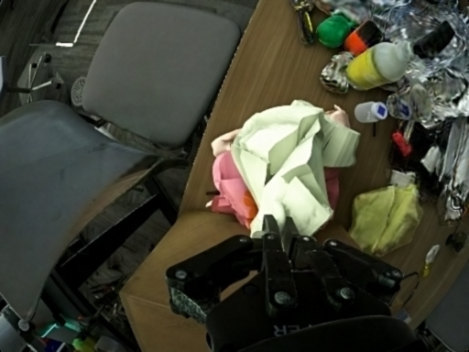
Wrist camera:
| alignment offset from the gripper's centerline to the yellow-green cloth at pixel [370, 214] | 23 centimetres to the right; 7 centimetres down. |
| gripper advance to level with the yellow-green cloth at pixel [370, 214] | 19 centimetres. |
